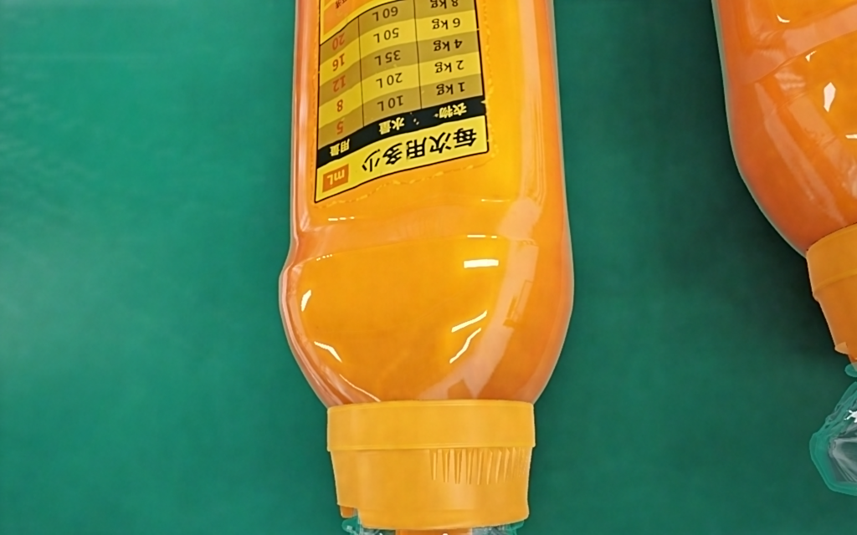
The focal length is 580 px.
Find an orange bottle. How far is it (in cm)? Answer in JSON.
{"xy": [458, 350], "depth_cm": 12.9}
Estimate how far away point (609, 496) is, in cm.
17.0
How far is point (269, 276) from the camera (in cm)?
23.2
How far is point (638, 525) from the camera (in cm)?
16.5
